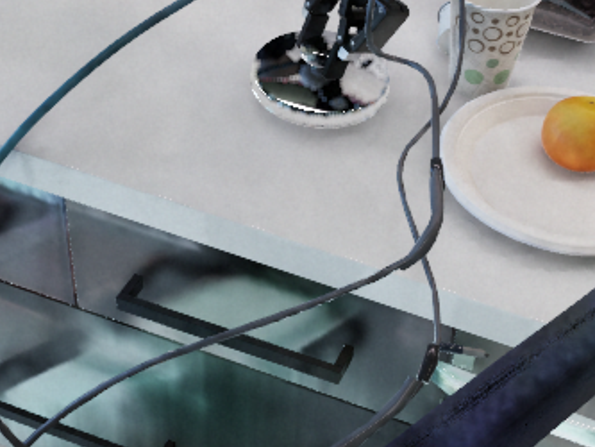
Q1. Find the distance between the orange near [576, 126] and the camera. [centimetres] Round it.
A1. Around 101 cm.

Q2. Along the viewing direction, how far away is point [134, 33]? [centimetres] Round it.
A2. Around 103 cm.

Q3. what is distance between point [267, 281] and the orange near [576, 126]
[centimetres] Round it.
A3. Around 30 cm.

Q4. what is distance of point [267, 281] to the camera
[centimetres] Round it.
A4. Around 103 cm.

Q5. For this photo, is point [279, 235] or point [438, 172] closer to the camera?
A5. Point [438, 172].

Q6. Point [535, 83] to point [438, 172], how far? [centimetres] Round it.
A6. Around 41 cm.

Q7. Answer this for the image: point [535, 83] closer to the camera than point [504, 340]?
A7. No.

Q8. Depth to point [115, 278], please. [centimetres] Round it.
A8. Around 111 cm.

